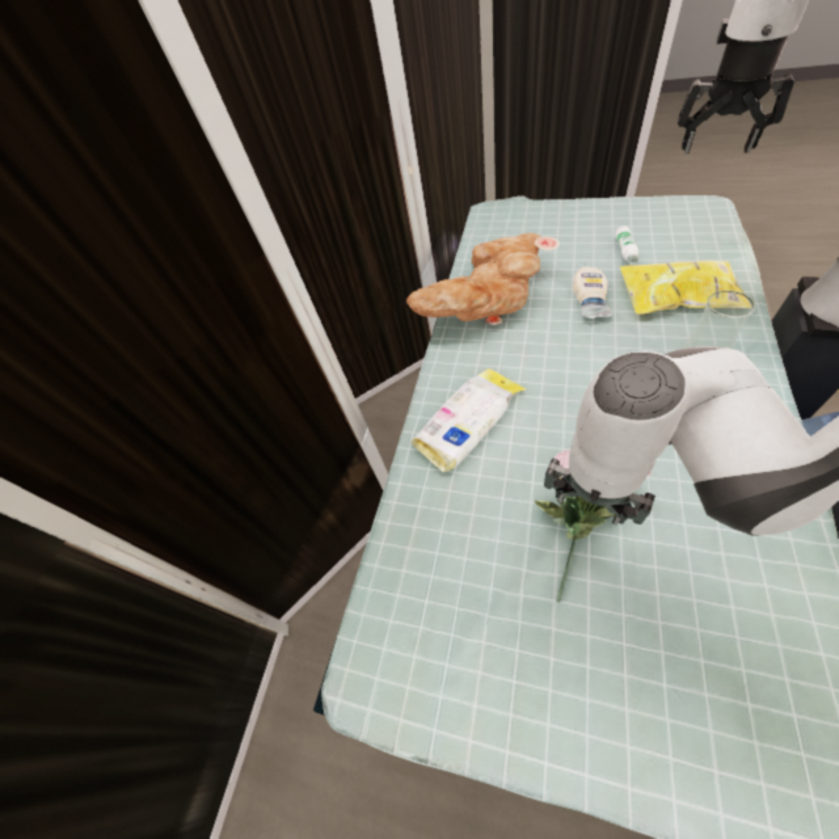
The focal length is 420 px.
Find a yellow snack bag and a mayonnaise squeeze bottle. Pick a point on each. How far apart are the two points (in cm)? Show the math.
Yellow snack bag: at (695, 289), depth ≈ 93.5 cm
Mayonnaise squeeze bottle: at (584, 289), depth ≈ 99.5 cm
Gap in the image plane ≈ 22.3 cm
Depth gap = 99.5 - 93.5 = 6.0 cm
Straight-line distance = √(gap in the image plane² + depth gap²) = √(22.3² + 6.0²) = 23.1 cm
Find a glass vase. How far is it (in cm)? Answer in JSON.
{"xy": [734, 307], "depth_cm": 67.2}
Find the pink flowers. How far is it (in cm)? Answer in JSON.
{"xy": [572, 518], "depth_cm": 68.1}
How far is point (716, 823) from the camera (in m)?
0.489
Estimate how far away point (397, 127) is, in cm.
123.1
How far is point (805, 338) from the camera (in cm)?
88.8
